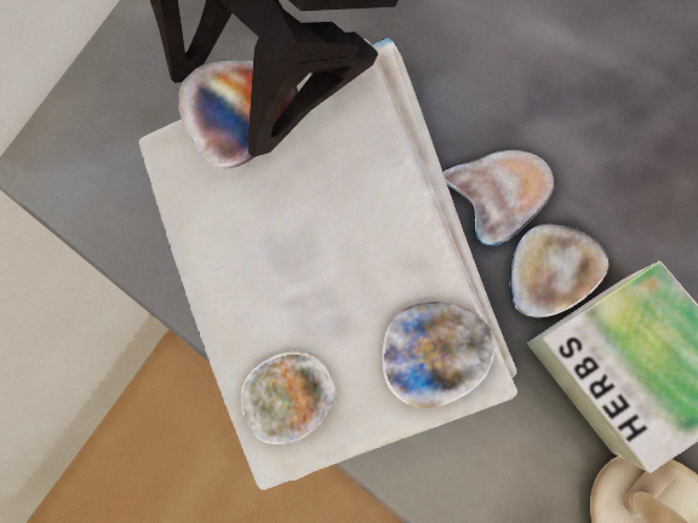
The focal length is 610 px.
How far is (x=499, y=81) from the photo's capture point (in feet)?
1.42

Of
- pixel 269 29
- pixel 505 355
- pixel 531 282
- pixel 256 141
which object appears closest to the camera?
pixel 269 29

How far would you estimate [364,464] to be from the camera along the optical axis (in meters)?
0.41

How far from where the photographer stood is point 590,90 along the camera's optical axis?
42.2 cm

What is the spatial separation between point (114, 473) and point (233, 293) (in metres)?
0.51

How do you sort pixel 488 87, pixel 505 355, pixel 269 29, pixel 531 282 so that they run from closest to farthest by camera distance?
pixel 269 29, pixel 505 355, pixel 531 282, pixel 488 87

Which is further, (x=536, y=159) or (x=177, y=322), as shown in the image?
(x=177, y=322)

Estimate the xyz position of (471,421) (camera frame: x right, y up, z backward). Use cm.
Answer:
(8.0, -10.5, -39.9)

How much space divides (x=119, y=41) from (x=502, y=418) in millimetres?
411

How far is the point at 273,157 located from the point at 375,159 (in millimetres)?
62

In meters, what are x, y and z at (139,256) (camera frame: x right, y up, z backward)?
(-0.157, 0.004, -0.458)

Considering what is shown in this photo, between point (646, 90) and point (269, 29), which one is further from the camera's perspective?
point (646, 90)

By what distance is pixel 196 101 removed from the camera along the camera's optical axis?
0.34m

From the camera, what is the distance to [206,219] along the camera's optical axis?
367 millimetres

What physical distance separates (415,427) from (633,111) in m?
0.26

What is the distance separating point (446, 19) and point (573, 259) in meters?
0.20

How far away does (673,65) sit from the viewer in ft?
1.36

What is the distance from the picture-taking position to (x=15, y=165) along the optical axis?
19.25 inches

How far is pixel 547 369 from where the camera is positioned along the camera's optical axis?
0.40 m

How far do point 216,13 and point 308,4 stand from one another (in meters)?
0.11

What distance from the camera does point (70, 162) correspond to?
18.93 inches

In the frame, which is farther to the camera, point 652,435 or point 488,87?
point 488,87

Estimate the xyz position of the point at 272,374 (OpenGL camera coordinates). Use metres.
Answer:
(-0.043, -0.063, -0.339)
